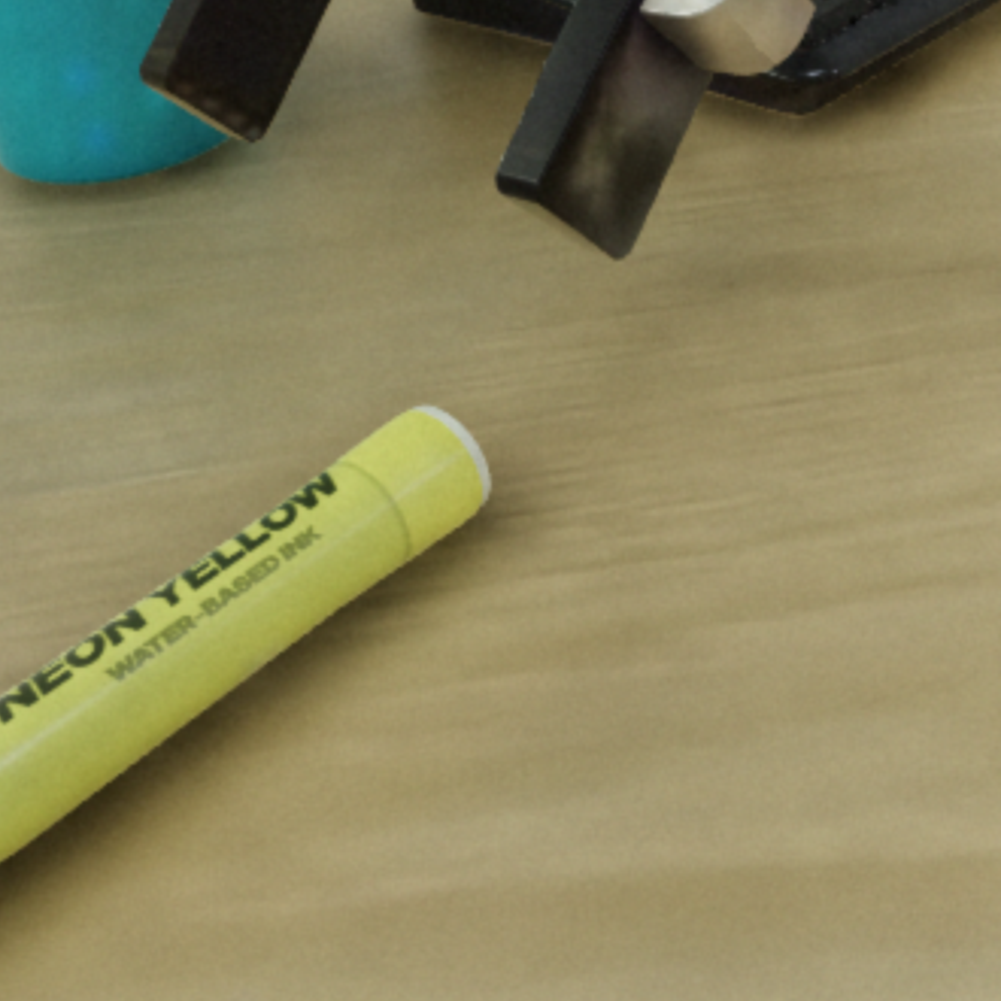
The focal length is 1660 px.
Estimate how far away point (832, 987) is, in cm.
17.9
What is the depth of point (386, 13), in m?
0.449
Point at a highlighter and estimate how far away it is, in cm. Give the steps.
Pixel: (398, 492)
Endpoints: (163, 585), (236, 685)
Apparent size = √((236 − 163)² + (685 − 585)²) = 124 px
Actual size ≈ 1.7 cm
Distance from the camera = focal length × actual size / apparent size = 1660 × 1.7 / 124 = 22.8 cm
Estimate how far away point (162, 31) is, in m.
0.242
